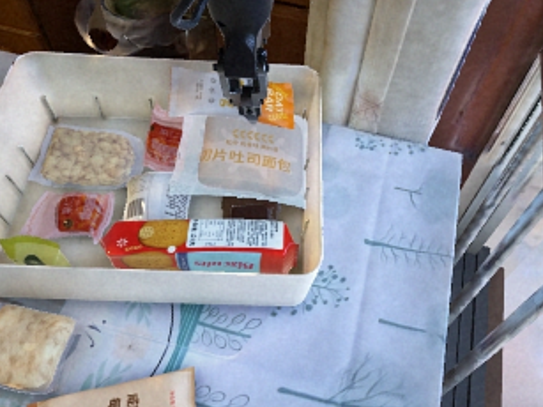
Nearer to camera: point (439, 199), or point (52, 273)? point (52, 273)
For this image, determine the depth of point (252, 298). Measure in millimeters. 439 millimeters
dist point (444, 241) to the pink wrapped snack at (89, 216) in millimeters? 362 millimeters
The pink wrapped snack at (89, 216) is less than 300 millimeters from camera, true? no
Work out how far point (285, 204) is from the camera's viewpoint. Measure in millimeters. 526 millimeters
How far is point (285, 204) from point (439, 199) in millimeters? 173 millimeters
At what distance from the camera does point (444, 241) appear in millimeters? 505 millimeters
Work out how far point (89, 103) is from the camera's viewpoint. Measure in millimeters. 577 millimeters
